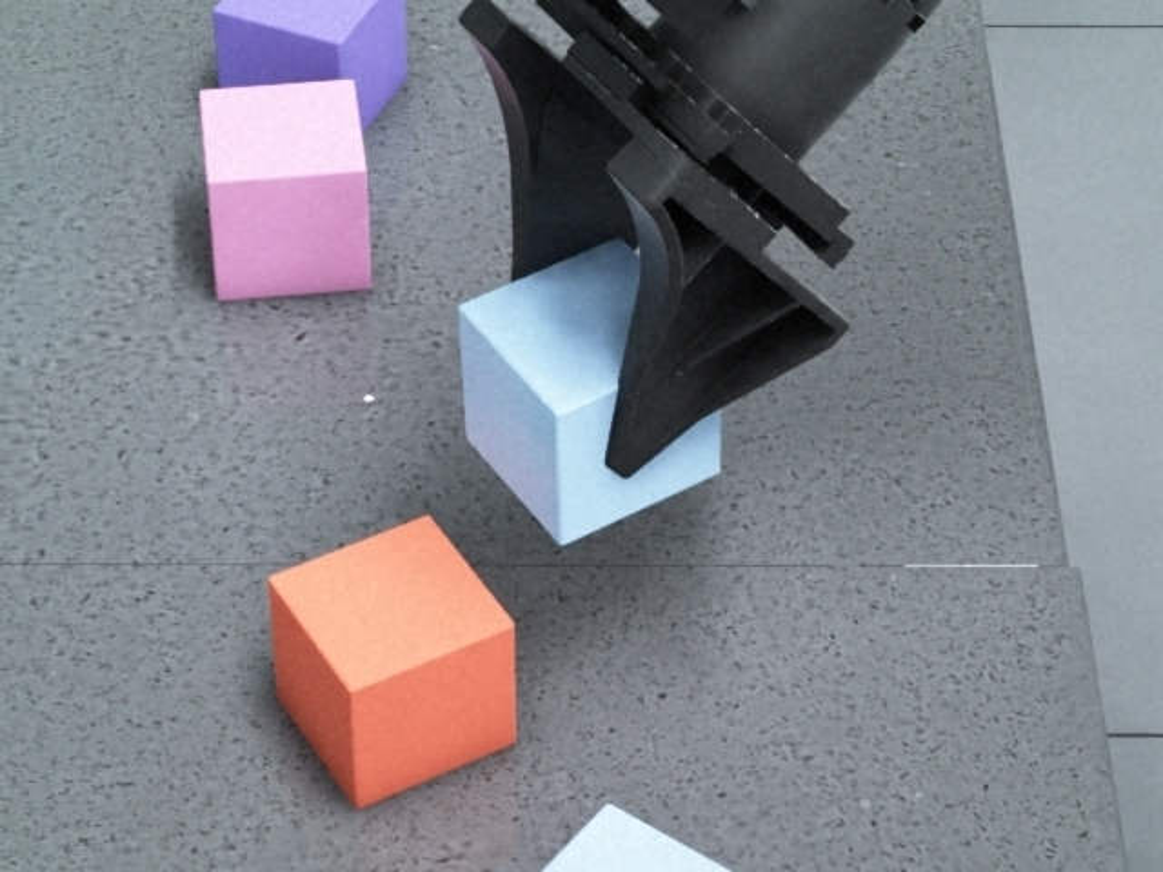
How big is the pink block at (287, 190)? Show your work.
Actual span ≈ 7.5 cm
Edges: (279, 85), (295, 295)
Apparent span = √((295 − 279)² + (295 − 85)²) = 211 px
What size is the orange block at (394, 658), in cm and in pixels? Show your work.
Actual span ≈ 7.5 cm
Edges: (347, 546), (443, 773)
Apparent span = √((443 − 347)² + (773 − 546)²) = 246 px
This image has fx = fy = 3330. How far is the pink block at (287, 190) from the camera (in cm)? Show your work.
Distance = focal length × actual span ÷ apparent span = 3330 × 7.5 ÷ 211 = 118.4 cm
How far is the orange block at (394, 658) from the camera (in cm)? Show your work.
Distance = focal length × actual span ÷ apparent span = 3330 × 7.5 ÷ 246 = 101.5 cm
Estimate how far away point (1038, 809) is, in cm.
100.7
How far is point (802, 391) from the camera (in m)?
1.146
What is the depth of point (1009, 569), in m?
1.083
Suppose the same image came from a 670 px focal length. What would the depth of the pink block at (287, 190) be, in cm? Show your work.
Distance = focal length × actual span ÷ apparent span = 670 × 7.5 ÷ 211 = 23.8 cm
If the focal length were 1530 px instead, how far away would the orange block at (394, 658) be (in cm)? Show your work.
Distance = focal length × actual span ÷ apparent span = 1530 × 7.5 ÷ 246 = 46.6 cm
